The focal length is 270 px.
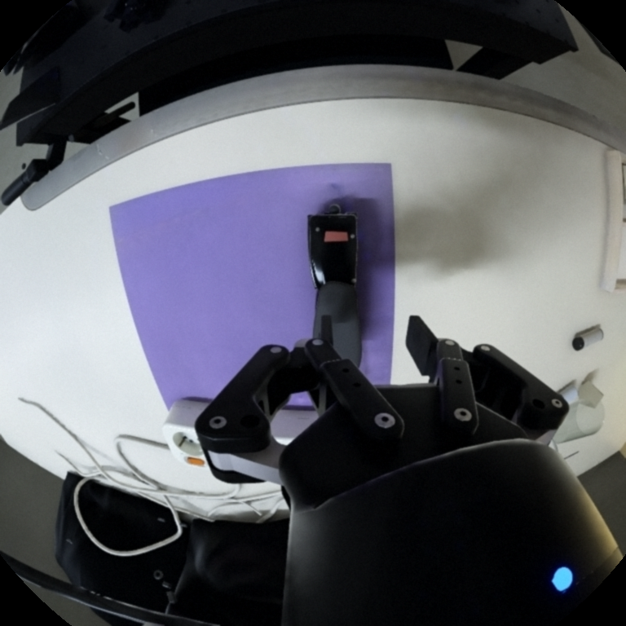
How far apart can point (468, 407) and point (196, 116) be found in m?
0.26

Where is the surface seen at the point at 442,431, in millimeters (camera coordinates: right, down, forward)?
(40, 37, 72)

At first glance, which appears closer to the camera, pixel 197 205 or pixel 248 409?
pixel 248 409

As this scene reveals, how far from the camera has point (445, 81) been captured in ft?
0.50

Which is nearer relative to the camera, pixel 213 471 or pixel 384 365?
pixel 213 471

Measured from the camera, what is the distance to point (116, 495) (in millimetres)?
382

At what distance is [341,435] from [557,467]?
0.06 meters

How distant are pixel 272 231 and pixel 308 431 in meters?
0.17

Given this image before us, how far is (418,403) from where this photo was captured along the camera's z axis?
0.09 m

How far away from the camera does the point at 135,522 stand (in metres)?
0.36

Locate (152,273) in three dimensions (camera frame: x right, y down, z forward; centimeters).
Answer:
(-15.1, -3.7, 22.4)

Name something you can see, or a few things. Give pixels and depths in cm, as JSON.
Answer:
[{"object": "small cylinder", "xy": [580, 344], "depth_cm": 22.3}, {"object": "light grey cable", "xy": [125, 554], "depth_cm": 26.7}]

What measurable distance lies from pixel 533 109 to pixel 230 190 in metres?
0.30

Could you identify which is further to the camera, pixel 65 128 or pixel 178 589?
pixel 178 589

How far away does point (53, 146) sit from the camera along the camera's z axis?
19.0 cm

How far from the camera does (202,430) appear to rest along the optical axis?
2.79 inches

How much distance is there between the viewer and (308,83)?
0.16 metres

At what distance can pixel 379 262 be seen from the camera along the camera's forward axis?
21.7 cm
